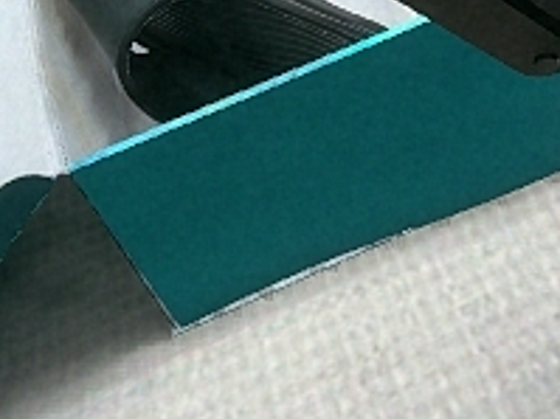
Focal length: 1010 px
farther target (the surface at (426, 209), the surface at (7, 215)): the surface at (426, 209)
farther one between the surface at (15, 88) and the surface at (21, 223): the surface at (15, 88)
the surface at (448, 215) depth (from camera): 0.432 m
